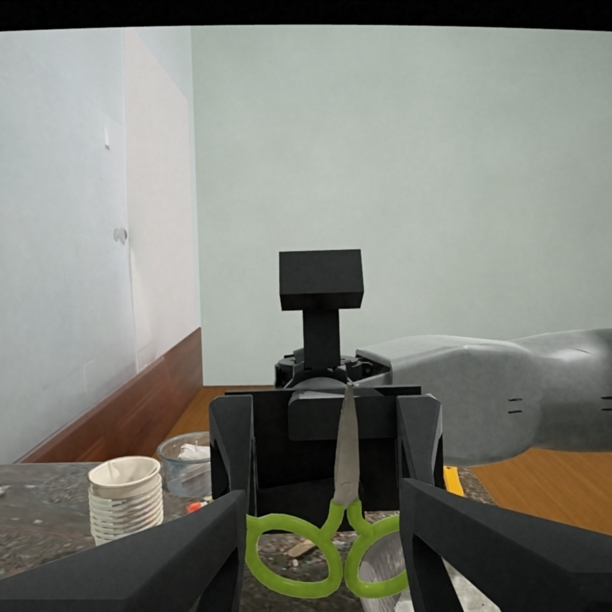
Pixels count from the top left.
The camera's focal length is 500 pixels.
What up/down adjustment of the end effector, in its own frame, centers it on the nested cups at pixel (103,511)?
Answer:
down by 16.4cm
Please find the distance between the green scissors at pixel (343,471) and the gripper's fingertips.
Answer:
3.7cm
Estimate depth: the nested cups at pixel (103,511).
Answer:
41.2cm
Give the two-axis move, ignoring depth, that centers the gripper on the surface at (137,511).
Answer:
left by 14.4cm, then down by 16.8cm
